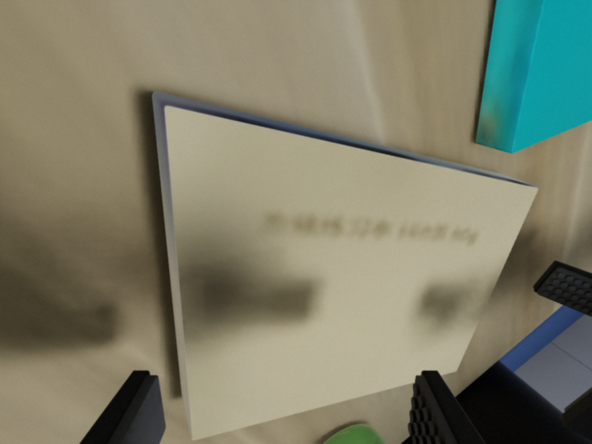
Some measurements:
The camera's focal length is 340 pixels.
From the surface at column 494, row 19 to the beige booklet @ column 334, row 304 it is 13.9 centimetres.
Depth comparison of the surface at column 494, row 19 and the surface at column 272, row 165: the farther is the surface at column 494, row 19.
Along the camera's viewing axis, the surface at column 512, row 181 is 16.2 centimetres out.
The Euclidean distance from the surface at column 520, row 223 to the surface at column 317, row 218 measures 13.2 centimetres.
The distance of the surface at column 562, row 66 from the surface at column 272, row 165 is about 14.1 centimetres.
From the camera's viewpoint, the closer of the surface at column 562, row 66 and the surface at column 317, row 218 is the surface at column 317, row 218.
